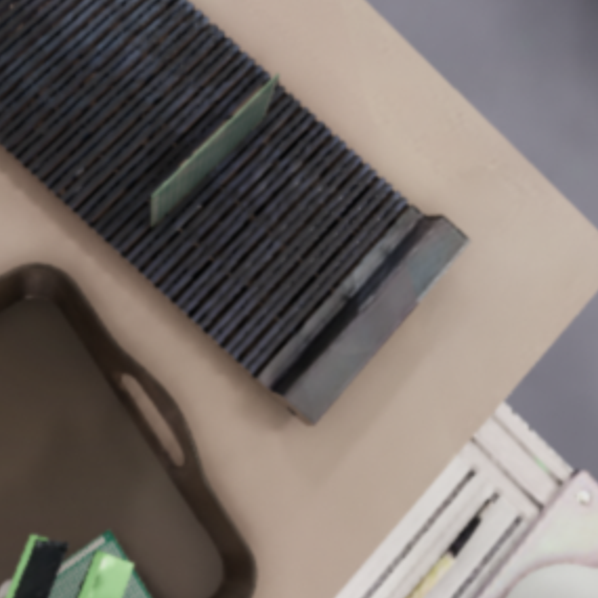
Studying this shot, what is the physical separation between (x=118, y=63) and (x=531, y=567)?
0.554m

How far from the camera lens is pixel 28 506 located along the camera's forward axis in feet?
1.949

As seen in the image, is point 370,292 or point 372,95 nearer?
point 370,292

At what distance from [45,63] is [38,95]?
0.023 meters

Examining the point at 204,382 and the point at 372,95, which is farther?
the point at 372,95

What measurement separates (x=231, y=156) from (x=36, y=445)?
246 mm

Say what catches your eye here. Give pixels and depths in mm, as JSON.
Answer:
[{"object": "green circuit board", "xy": [229, 139], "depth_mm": 600}, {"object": "pen", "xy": [443, 569], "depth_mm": 767}]

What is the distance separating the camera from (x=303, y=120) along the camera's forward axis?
64.9 centimetres

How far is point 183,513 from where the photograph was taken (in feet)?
2.002

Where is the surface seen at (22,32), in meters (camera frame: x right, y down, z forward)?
(-0.202, -0.195, 0.619)

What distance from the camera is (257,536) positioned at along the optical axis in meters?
0.620

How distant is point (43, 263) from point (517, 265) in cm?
36.5

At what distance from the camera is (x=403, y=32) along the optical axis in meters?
1.680

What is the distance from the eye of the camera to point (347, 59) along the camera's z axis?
68.9 cm

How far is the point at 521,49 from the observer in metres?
1.718

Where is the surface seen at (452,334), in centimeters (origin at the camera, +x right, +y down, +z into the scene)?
(11.9, 2.7, 66.7)

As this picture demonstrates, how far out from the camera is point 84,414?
609 millimetres
